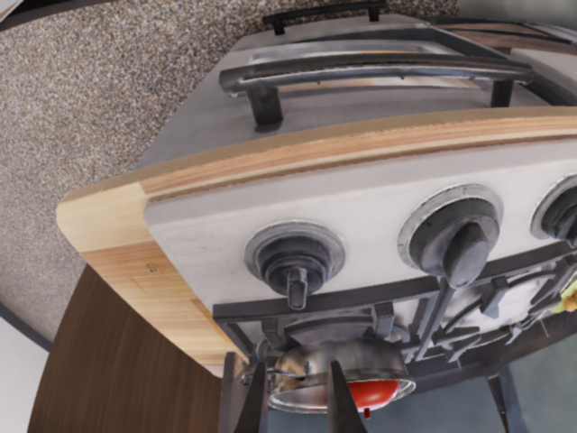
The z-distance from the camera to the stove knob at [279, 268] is 12 centimetres.
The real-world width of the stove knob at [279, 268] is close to 3 centimetres.
